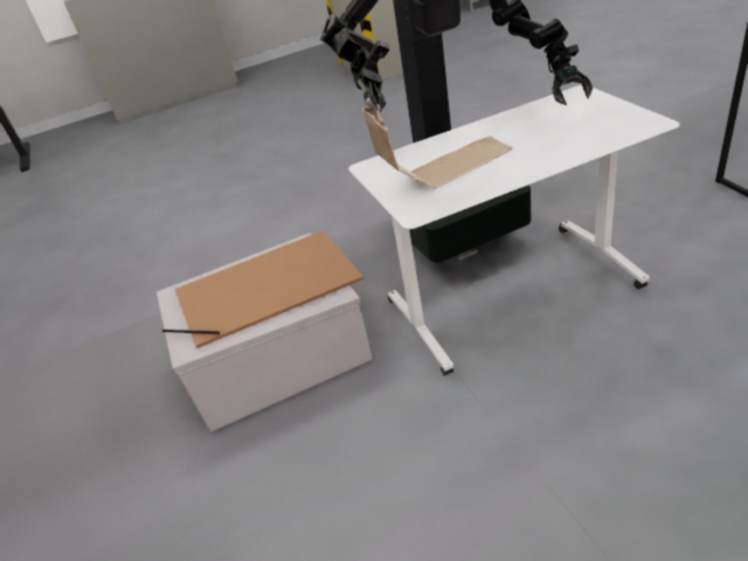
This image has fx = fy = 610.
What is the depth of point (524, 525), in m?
2.02
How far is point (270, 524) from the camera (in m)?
2.18
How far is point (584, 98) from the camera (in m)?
2.67
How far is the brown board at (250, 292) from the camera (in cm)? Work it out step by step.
Real span: about 72.8 cm
Opposite edges: (186, 318), (344, 255)
Span in pixels = sqrt((344 - 186)^2 + (318 - 255)^2) = 170 px
Depth = focal length * real span / span in pixels = 610 * 72.8 / 170 = 261.2 cm
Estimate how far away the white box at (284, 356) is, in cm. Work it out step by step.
Real span: about 77.8 cm
Opposite edges: (183, 383), (366, 336)
Span in pixels = sqrt((366 - 183)^2 + (383 - 336)^2) = 189 px
Depth = focal length * real span / span in pixels = 610 * 77.8 / 189 = 251.1 cm
